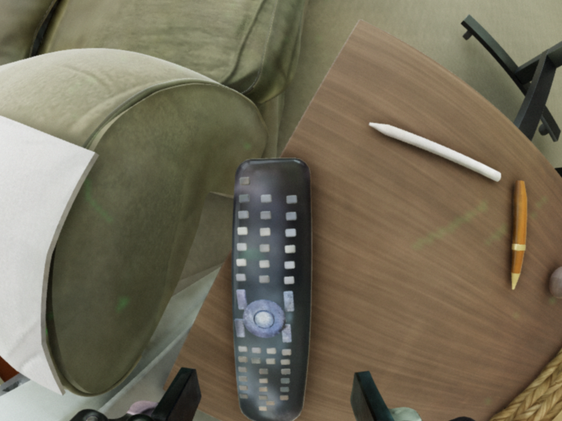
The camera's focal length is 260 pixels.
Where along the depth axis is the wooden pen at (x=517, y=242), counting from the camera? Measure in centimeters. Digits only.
15.9

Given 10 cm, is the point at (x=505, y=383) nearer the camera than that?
No.

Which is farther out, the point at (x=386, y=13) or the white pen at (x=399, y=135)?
point at (x=386, y=13)

